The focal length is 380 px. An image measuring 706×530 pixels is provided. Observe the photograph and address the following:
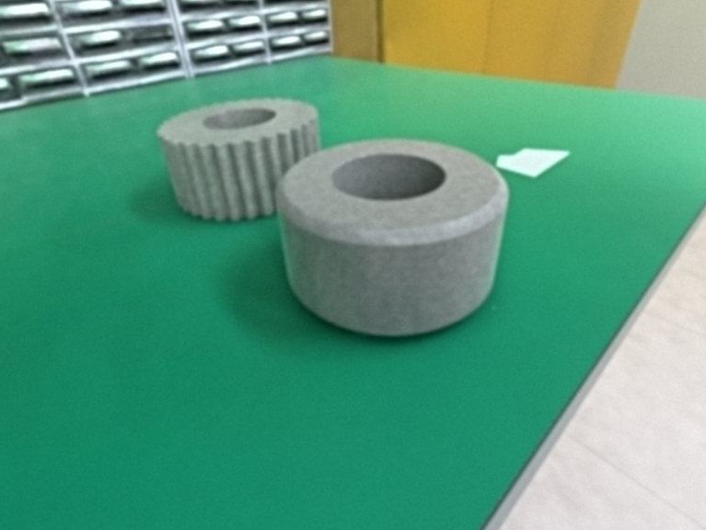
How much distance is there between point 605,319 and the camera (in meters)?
0.165

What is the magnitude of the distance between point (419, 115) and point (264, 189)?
0.807 ft

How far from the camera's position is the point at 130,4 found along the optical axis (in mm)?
531

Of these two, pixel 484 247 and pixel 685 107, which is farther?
pixel 685 107

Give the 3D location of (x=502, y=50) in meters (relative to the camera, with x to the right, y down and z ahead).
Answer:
(0.497, -0.729, 1.228)

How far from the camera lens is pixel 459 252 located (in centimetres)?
13.8

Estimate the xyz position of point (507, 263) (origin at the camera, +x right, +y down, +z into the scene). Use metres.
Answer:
(0.076, -0.003, 0.197)

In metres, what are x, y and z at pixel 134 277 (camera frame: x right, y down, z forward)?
(-0.115, 0.004, 0.199)

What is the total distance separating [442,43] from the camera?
1.015m

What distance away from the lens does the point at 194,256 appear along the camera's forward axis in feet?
0.694

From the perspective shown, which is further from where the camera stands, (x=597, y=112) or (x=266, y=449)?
(x=597, y=112)

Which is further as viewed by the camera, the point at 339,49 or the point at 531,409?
the point at 339,49

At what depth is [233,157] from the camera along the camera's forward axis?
215 mm

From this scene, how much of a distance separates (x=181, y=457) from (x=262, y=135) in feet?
0.537

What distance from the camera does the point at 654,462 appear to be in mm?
969

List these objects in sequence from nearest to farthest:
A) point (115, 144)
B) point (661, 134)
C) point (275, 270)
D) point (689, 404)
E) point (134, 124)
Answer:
point (275, 270) → point (661, 134) → point (115, 144) → point (134, 124) → point (689, 404)

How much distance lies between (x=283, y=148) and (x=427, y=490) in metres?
0.183

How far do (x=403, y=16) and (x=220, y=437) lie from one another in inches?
40.13

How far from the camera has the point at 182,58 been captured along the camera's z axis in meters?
0.618

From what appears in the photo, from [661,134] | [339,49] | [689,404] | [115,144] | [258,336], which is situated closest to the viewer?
[258,336]

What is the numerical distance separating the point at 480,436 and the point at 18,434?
15.3 cm

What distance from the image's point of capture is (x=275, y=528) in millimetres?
111

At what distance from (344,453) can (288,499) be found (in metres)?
0.020
